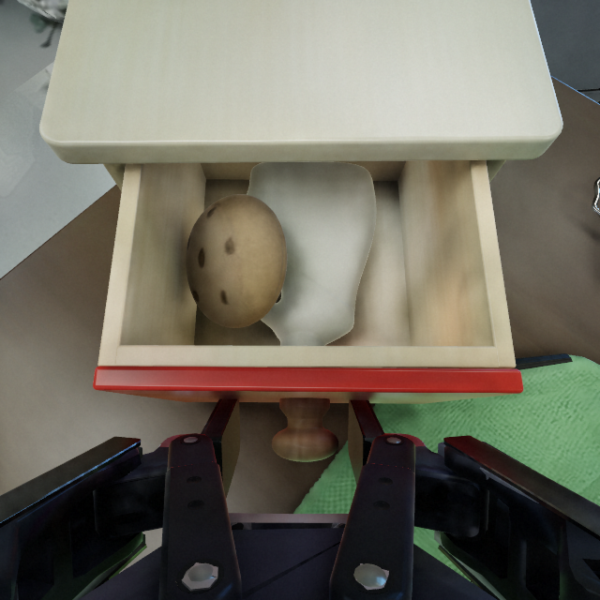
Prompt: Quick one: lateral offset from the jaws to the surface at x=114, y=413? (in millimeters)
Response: left by 86 millimeters

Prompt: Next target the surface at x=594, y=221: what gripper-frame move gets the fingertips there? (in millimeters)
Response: right by 169 millimeters / up by 86 millimeters / forward by 81 millimeters

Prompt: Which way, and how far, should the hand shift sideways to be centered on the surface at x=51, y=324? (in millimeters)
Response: left by 125 millimeters

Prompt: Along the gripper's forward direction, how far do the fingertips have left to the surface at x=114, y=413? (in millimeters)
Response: 34 millimeters

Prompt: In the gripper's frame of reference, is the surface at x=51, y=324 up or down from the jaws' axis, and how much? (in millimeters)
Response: up by 31 millimeters

